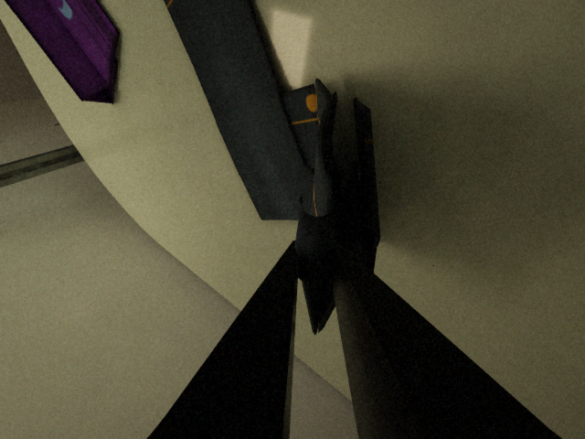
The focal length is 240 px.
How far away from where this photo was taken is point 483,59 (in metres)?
0.165

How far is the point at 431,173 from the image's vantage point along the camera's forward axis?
0.221 metres

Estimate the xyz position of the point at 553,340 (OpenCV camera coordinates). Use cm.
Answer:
(25.4, 11.8, 23.6)

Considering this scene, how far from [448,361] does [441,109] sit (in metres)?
0.207

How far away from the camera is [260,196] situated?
1.212 feet

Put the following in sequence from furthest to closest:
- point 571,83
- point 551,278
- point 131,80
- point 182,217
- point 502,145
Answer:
point 182,217, point 131,80, point 551,278, point 502,145, point 571,83

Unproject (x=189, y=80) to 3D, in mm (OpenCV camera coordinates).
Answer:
(-146, -196, 343)

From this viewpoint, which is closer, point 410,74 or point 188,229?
point 410,74

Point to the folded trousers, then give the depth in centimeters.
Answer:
(249,104), 29.0 centimeters

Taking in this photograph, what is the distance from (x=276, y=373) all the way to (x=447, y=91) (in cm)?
22.4

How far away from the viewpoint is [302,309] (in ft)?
1.650

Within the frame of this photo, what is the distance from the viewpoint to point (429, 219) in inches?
9.64

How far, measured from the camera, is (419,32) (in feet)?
0.580

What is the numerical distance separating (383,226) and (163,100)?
0.402 m

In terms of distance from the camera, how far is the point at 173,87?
372 millimetres

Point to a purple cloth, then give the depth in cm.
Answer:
[82, 28], 40.8 cm

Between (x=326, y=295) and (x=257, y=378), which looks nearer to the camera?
(x=257, y=378)

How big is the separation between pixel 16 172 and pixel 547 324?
1.337 m

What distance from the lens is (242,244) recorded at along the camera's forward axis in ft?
1.662
